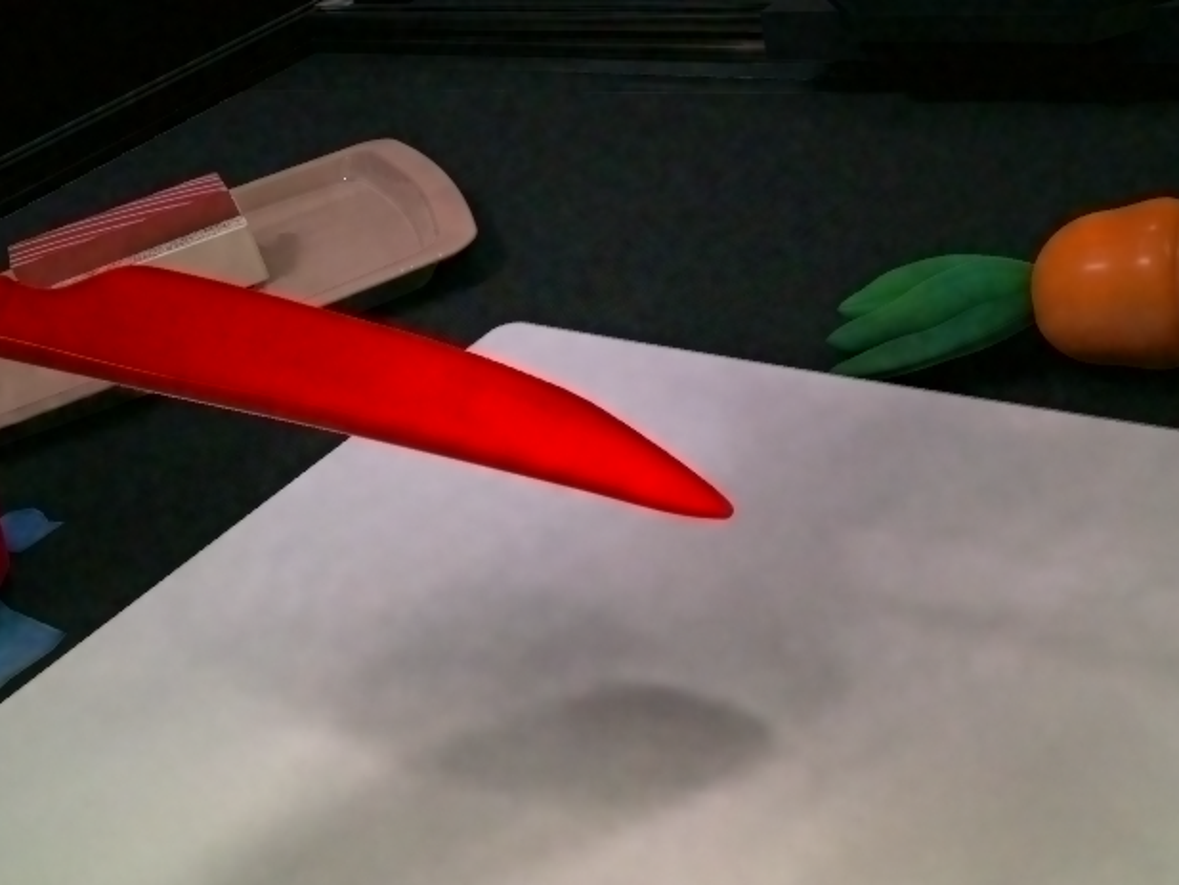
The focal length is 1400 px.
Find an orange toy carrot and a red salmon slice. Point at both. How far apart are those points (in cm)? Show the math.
Orange toy carrot: at (1116, 283), depth: about 32.3 cm
Red salmon slice: at (125, 239), depth: about 48.6 cm
Offset in the image plane: about 29.3 cm
Depth offset = 48.6 - 32.3 = 16.3 cm
Distance = sqrt(offset in the image plane^2 + depth offset^2) = sqrt(29.3^2 + 16.3^2) = 33.5 cm
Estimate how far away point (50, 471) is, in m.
0.431
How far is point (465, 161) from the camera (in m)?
0.573
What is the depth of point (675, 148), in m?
0.534
